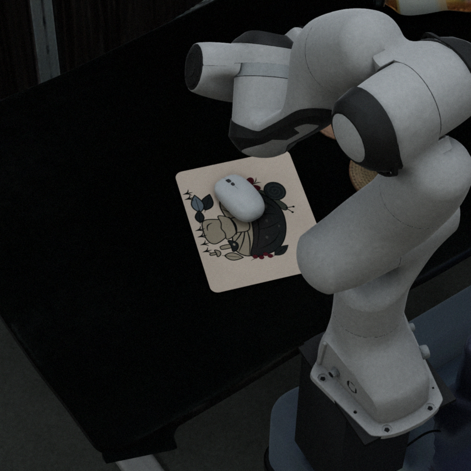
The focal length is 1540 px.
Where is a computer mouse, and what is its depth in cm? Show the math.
Location: (237, 192)
Edge pixels: (227, 209), (253, 186)
Size in pixels = √((253 - 227)² + (209 - 186)²) = 35 px
Actual size ≈ 6.0 cm
Distance from the camera = focal length · actual size / size in pixels = 1540 · 6.0 / 35 = 264.0 cm
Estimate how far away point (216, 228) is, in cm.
263.0
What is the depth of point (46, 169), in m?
2.71
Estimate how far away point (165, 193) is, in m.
2.68
